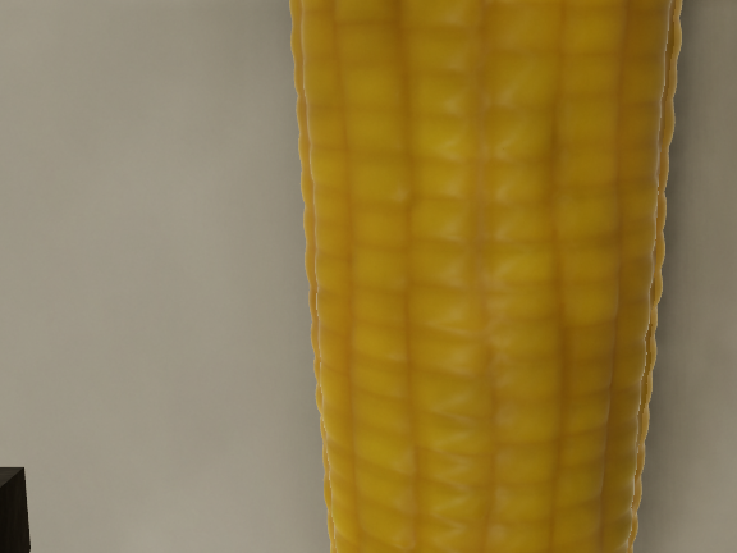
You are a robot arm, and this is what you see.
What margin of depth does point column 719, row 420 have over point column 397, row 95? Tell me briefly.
40 millimeters.
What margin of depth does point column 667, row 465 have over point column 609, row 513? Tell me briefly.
27 millimeters.
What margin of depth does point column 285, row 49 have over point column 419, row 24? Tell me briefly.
68 millimeters.
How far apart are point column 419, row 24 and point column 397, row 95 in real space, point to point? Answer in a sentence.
I get 8 millimeters.
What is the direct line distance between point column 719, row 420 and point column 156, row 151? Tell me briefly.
~118 millimeters
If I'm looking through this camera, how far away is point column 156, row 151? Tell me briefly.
About 193 millimeters from the camera.
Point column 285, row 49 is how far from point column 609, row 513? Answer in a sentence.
I'd say 99 millimeters.
